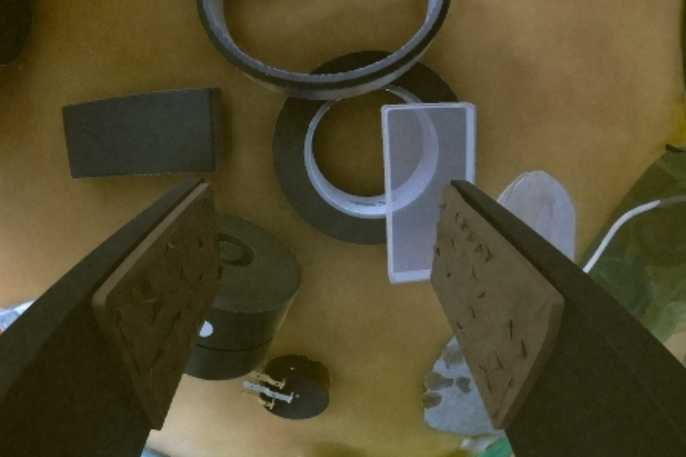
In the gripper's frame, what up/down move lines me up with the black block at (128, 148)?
It's 0.5in up in the gripper's frame.
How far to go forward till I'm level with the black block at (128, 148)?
About 2.0in along the axis.
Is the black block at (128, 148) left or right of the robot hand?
Left, judging by the image.
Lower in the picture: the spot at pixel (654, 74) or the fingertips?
The fingertips are lower in the picture.
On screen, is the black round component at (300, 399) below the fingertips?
Yes.
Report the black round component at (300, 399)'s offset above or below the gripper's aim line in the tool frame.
It's 4.6in down.
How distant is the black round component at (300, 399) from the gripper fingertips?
Around 5.0in, I'd say.
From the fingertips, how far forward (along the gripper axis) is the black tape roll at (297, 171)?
The black tape roll at (297, 171): 1.8in.
